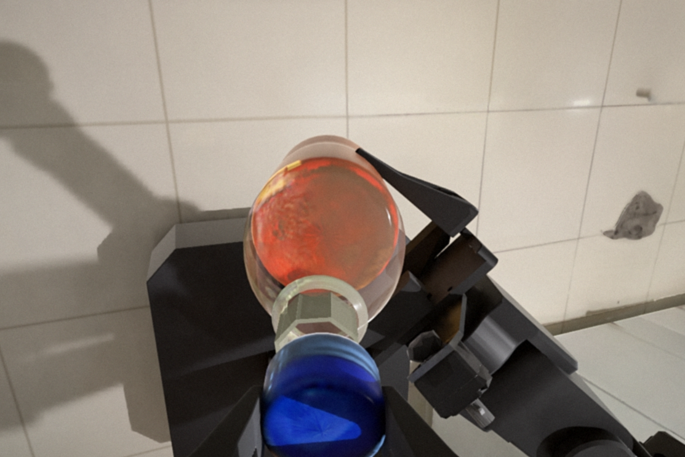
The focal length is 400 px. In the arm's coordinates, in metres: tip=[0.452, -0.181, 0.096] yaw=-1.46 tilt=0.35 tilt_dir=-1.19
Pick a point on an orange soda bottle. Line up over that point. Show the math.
Orange soda bottle: at (352, 263)
Going straight down, the gripper lands at: (289, 341)
Error right in the image ≈ 0.027 m
Error up in the image ≈ 0.023 m
Image right, in the arm's axes = (cos(yaw), sin(yaw)) = (cos(-1.46), sin(-1.46)) = (0.111, -0.994)
Image up, in the arm's axes = (-sin(yaw), cos(yaw)) = (0.994, 0.111)
Move = error right × image right + error up × image up = 0.027 × (0.111, -0.994) + 0.023 × (0.994, 0.111) = (0.026, -0.024) m
New position = tip + move = (0.452, -0.181) + (0.026, -0.024) = (0.478, -0.205) m
Length of the move = √(0.026² + (-0.024)²) = 0.035 m
Lined up to begin with (within 0.02 m)? 0.035 ≥ 0.02, so no
